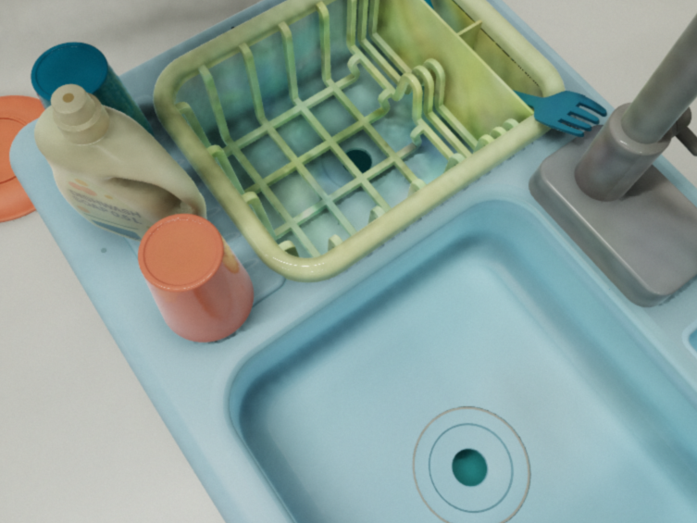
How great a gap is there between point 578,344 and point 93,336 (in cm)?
27.8

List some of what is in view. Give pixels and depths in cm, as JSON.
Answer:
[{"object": "soap bottle", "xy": [108, 179], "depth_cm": 22.5}, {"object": "yellow green dish basket", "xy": [484, 74], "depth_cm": 32.0}, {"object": "blue toy fork", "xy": [547, 110], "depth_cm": 30.1}, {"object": "red cup", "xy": [188, 294], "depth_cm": 21.9}, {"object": "grey toy faucet", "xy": [646, 224], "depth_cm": 27.6}]

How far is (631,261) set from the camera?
0.269m

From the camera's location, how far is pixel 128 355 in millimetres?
266

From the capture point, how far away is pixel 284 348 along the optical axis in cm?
29.2

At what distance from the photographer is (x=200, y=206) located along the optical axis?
24.9 centimetres

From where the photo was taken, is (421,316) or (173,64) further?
(421,316)

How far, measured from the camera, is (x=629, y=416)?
31.5 centimetres

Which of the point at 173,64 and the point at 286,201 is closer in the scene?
the point at 173,64

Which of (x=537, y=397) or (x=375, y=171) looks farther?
(x=375, y=171)

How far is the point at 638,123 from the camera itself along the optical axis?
0.236 meters

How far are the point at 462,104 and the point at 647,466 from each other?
0.705 feet

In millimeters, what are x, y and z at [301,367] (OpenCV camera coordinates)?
(-25, 55, 318)

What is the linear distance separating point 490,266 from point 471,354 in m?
0.053

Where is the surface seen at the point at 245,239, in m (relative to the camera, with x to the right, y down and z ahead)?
(-0.047, -0.010, 0.280)

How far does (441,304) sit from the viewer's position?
33.6 cm

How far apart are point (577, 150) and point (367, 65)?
13.9 cm

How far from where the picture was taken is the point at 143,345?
264mm
